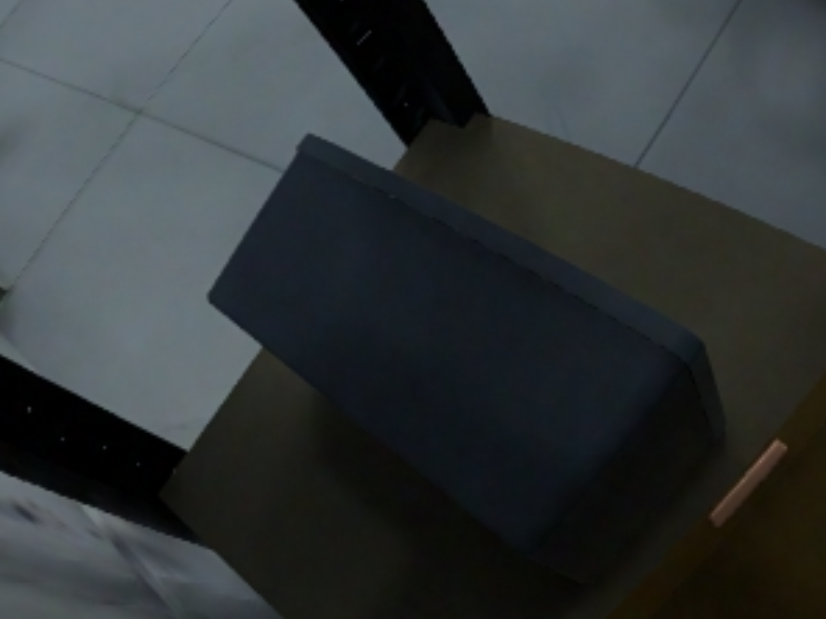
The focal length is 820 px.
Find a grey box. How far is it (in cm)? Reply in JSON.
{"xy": [442, 338], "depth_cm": 30.9}
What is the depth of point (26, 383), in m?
0.392
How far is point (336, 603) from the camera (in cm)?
40.4
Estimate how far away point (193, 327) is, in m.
0.760
